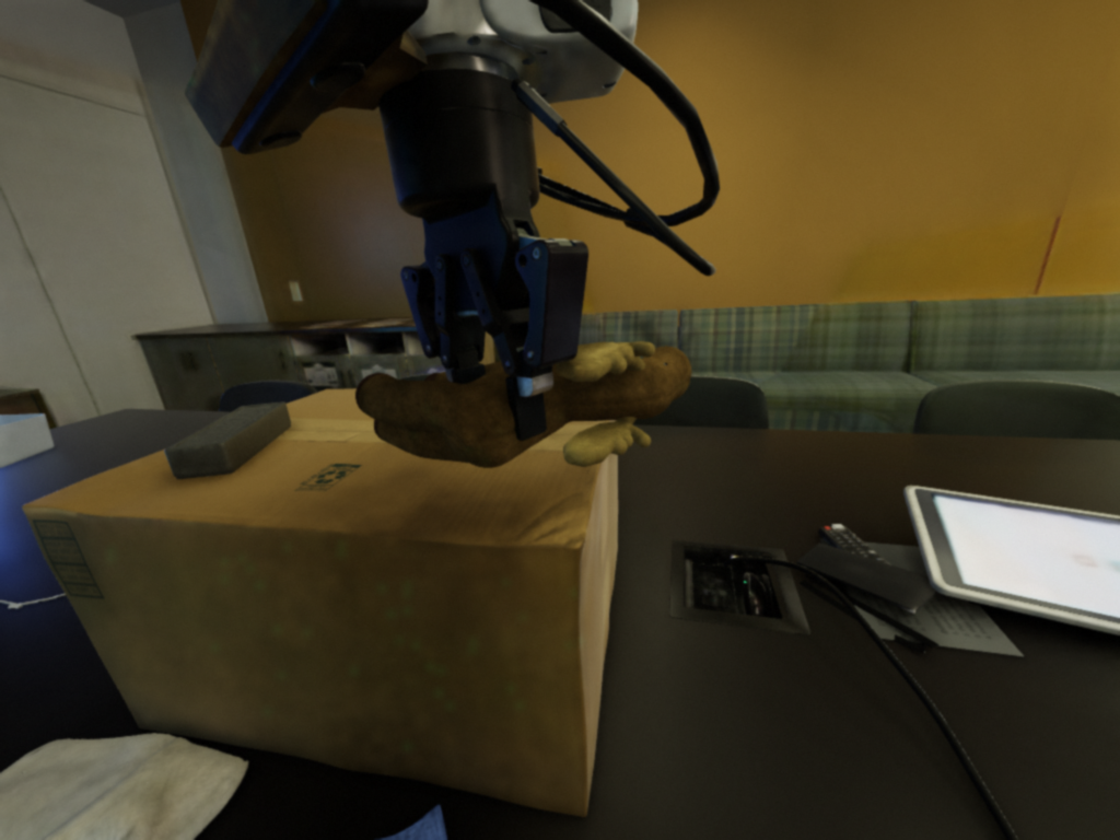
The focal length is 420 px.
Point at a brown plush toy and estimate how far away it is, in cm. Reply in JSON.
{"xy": [405, 408], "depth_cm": 24.4}
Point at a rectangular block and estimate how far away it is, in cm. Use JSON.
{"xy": [234, 445], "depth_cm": 39.6}
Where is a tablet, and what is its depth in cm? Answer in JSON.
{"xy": [981, 540], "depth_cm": 54.4}
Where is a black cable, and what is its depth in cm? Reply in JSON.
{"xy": [977, 783], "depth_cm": 33.6}
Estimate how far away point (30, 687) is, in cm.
49.0
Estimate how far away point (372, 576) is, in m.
0.300
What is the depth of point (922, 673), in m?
0.444
